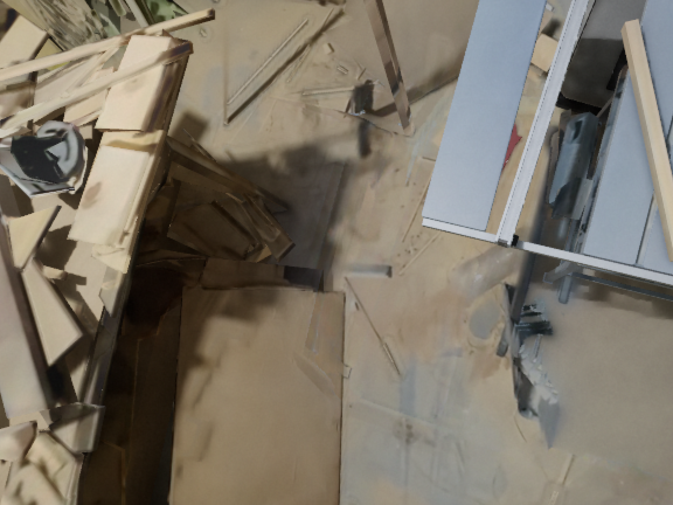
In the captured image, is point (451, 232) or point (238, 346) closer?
point (451, 232)

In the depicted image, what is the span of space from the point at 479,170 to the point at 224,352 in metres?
0.998

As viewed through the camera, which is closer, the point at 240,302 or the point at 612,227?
the point at 612,227

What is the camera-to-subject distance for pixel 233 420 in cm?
155.1

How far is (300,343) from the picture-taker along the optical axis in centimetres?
175.0

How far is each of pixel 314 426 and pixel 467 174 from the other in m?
1.189

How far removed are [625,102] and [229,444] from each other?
4.652ft

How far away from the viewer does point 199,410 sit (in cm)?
147.7

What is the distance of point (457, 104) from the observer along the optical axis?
0.980 meters

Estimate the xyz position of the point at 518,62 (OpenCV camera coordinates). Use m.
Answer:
(0.367, -0.383, 0.953)

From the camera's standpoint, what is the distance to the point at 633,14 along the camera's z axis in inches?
60.58

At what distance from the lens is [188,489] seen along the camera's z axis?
4.731 ft

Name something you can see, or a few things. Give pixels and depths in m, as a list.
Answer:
- aluminium rip fence (568, 45): 0.879 m
- grey side table extension (492, 59): 0.969 m
- brown sheet (266, 379): 1.645 m

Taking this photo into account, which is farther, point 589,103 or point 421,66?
point 421,66

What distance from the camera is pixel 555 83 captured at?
0.880 metres

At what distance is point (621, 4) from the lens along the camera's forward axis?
1.554m

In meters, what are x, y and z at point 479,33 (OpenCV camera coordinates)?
(0.297, -0.454, 0.983)

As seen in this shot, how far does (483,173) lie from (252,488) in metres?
1.260
